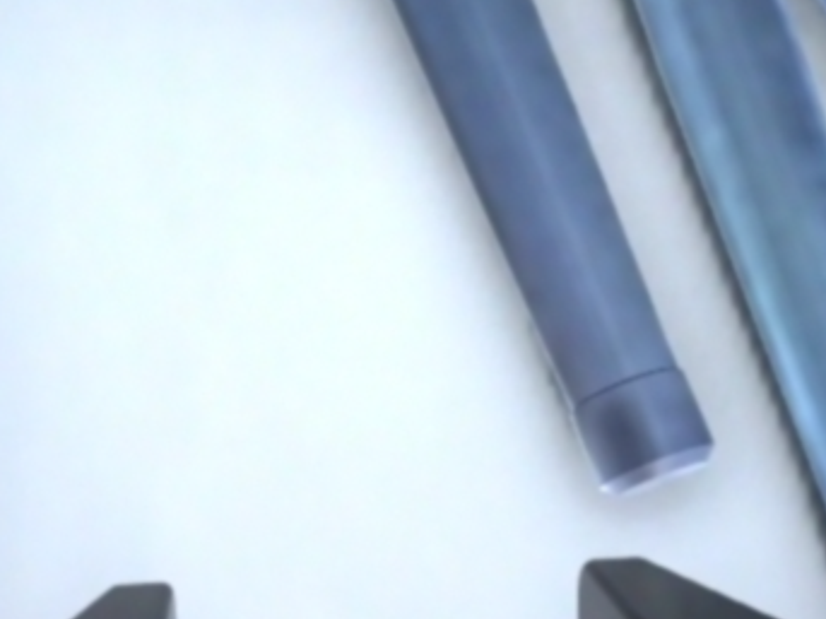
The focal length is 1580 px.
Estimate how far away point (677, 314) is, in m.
0.191
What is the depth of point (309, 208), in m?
0.194
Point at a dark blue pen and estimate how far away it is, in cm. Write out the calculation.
Pixel: (468, 3)
Edges: (445, 127), (563, 78)
Size in the image = sqrt((563 - 445)**2 + (127 - 78)**2) = 128 px
Real size ~ 1.5 cm
Distance from the camera = focal length * real size / size in the image = 1580 * 1.5 / 128 = 18.5 cm
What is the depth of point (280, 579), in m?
0.179
